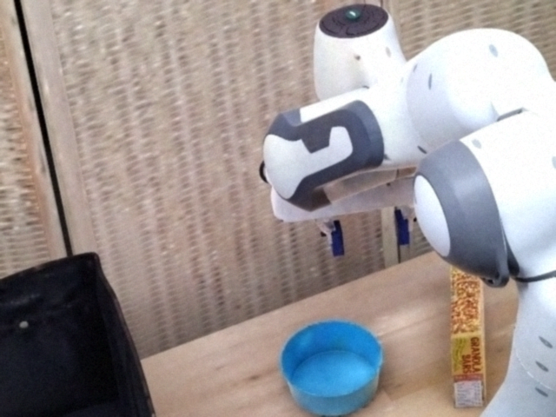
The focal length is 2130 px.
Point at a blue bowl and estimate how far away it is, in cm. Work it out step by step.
Pixel: (341, 367)
Edges: (281, 368), (379, 368)
Size in the image = 379 - 281 = 98 px
Real size ≈ 11.4 cm
Distance = focal length * real size / size in the image = 2130 * 11.4 / 98 = 247.8 cm
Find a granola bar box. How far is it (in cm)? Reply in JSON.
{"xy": [465, 379], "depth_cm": 239.6}
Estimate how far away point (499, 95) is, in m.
1.716
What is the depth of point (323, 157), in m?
1.946
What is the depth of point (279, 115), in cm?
204.6
